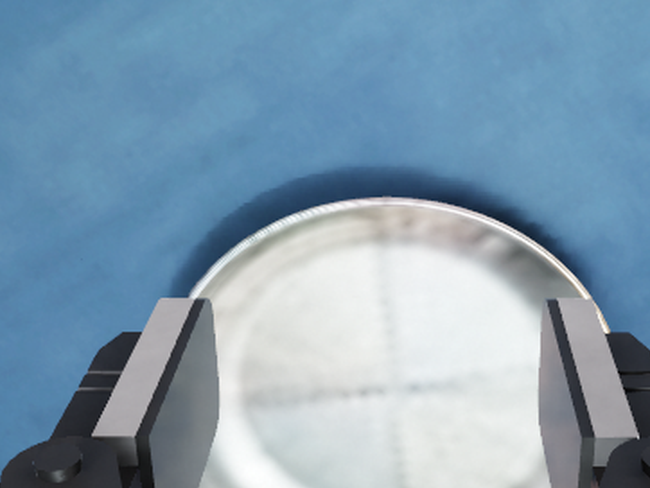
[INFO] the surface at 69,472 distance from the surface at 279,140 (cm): 20.4
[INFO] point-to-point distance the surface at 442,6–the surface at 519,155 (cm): 4.8
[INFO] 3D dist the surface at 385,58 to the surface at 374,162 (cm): 3.1
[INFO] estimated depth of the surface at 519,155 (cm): 31.1
